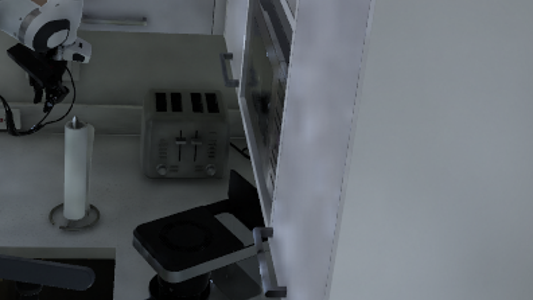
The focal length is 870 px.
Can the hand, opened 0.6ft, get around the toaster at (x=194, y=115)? no
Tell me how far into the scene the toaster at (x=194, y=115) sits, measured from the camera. roughly 9ft
